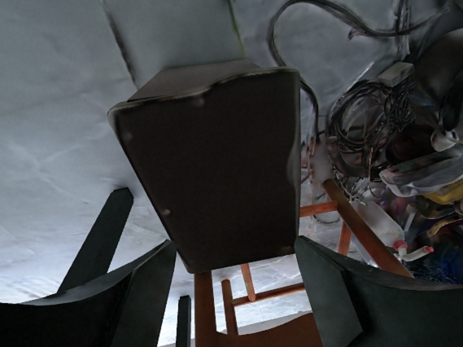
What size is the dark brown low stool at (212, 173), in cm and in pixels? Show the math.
True size: about 34.9 cm
Opposite edges: (199, 65), (225, 267)
Size in the image = sqrt((225 - 199)^2 + (267 - 65)^2) = 204 px
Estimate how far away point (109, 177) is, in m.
0.542
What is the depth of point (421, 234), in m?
0.668
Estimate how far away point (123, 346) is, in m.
0.077
